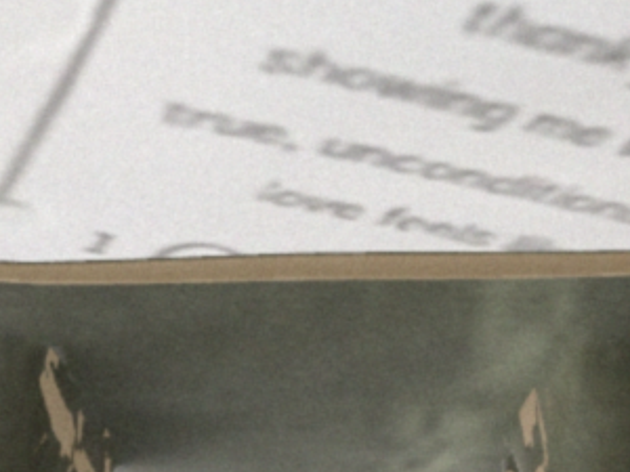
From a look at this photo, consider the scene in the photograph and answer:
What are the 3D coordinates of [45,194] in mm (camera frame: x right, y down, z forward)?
(-39, -6, 166)

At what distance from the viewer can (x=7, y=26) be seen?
128mm

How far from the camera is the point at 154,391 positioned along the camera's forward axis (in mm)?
124

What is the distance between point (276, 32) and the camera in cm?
13.0

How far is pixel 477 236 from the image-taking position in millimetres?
181

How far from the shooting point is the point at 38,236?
0.18m

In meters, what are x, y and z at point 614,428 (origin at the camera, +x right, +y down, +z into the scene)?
(0.028, 0.018, 0.111)

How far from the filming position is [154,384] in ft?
0.40

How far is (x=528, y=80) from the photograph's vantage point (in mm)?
140

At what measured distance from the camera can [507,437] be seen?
14.1 centimetres

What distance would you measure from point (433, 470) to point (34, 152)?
69 mm

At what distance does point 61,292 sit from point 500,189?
0.276 feet

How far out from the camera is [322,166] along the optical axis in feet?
0.52

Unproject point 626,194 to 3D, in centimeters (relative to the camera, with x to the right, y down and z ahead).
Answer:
(4.5, -0.6, 16.8)
